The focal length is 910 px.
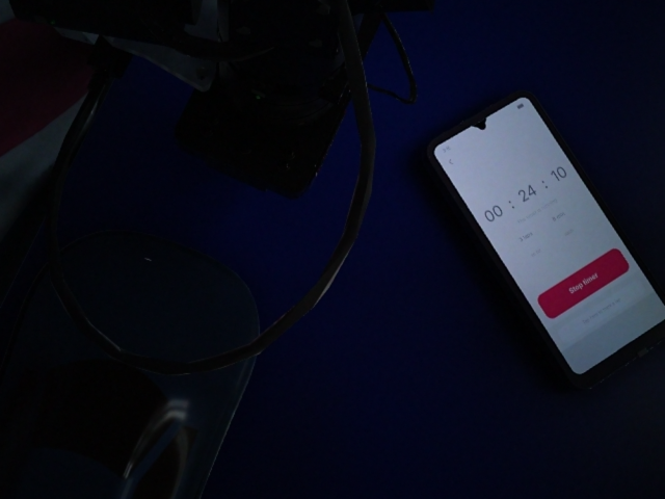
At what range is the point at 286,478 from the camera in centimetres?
49.3

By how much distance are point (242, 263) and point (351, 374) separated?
88mm

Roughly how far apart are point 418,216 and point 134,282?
0.170m

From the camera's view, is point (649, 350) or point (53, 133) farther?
point (649, 350)

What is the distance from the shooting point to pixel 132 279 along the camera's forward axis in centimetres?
45.8

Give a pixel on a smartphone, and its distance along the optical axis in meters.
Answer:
(502, 157), 0.527 meters

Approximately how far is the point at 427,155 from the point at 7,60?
23.1cm

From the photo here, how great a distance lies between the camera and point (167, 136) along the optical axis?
1.711 feet

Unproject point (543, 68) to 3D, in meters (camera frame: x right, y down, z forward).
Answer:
(0.130, -0.111, 0.555)

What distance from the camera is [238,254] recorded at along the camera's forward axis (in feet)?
1.684

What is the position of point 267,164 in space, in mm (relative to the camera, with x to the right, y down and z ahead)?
(-30, -38, 411)

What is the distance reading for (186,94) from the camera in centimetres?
52.8

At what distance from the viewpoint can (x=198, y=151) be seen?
1.343 ft

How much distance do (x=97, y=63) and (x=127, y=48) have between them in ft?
0.078

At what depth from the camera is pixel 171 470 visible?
0.433 m

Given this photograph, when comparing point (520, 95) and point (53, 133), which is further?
point (520, 95)

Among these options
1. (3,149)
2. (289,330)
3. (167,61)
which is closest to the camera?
(167,61)

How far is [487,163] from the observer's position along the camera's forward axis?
0.525 metres
